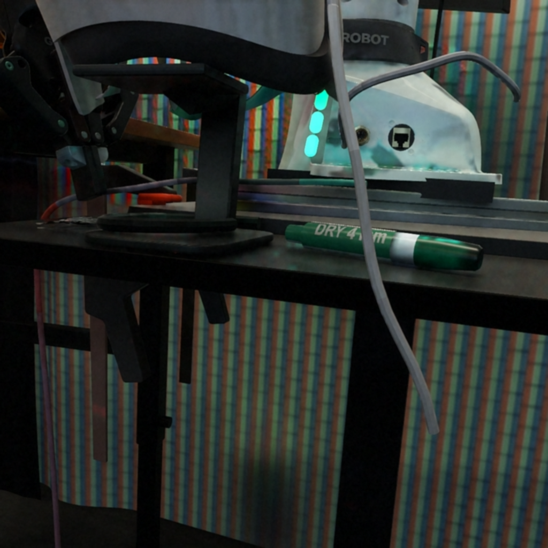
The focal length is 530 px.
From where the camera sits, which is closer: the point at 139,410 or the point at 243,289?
the point at 243,289

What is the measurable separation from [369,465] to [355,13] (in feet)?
1.462

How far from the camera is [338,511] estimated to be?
578mm

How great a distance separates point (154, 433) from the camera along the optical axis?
92.3 centimetres

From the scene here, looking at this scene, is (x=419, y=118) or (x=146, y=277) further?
(x=419, y=118)

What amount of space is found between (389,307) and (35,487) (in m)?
1.368

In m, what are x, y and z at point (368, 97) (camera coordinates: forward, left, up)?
(0.485, -0.086, 0.161)

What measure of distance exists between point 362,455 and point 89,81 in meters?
0.435

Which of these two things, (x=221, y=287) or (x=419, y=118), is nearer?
(x=221, y=287)

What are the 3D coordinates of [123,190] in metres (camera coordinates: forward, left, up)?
(0.445, 0.125, 0.070)

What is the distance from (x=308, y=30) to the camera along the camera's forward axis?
0.276 meters

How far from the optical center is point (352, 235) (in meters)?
0.316

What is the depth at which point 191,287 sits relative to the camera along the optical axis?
0.959 ft

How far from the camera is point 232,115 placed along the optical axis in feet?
1.132

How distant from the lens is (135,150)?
2.468 feet

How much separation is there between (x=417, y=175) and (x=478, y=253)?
0.674ft

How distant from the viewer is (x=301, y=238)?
1.105ft
